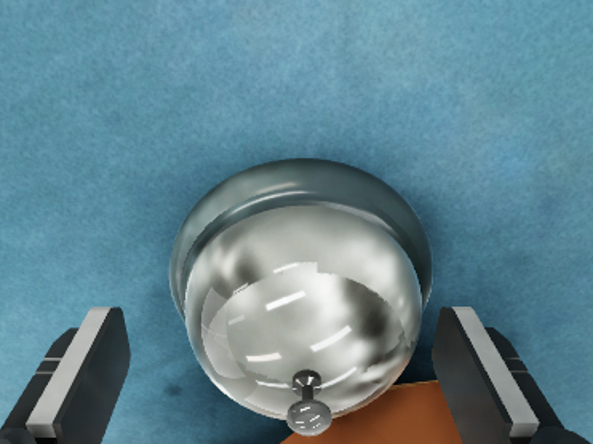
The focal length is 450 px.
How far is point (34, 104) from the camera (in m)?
0.120
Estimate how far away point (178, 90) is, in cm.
11.8
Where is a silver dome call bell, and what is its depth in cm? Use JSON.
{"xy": [259, 277], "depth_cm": 10.5}
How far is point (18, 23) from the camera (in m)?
0.111
